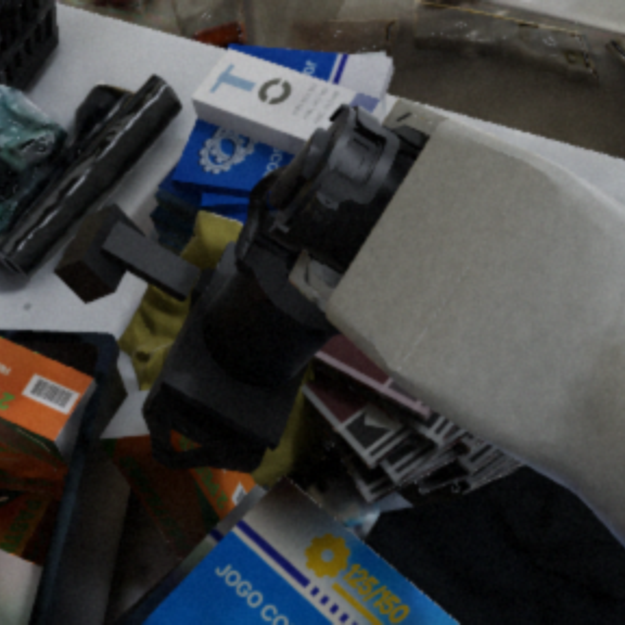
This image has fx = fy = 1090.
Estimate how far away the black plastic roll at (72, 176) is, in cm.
89.1
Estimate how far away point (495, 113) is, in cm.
171.8
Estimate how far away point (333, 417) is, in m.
0.654
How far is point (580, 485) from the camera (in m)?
0.330
